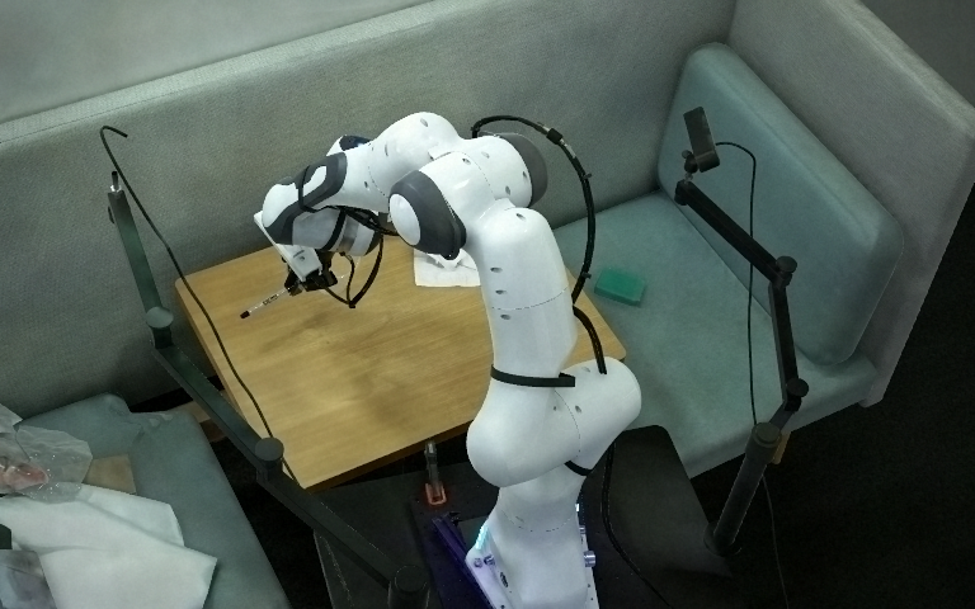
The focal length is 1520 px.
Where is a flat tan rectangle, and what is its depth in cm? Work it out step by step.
Location: (103, 477)
Edges: (89, 465), (133, 475)
Apparent span = √((133 − 89)² + (475 − 465)²) = 45 px
True span ≈ 8.0 cm
Distance = focal length × true span / apparent span = 1520 × 8.0 / 45 = 270.2 cm
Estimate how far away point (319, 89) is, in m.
2.621
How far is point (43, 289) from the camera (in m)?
2.631
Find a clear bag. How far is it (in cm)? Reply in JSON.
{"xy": [61, 470], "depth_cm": 263.8}
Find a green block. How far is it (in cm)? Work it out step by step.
Location: (606, 283)
Edges: (598, 279), (641, 293)
Apparent span = √((641 − 598)² + (293 − 279)²) = 45 px
True span ≈ 9.2 cm
Distance = focal length × true span / apparent span = 1520 × 9.2 / 45 = 310.8 cm
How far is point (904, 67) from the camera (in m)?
2.650
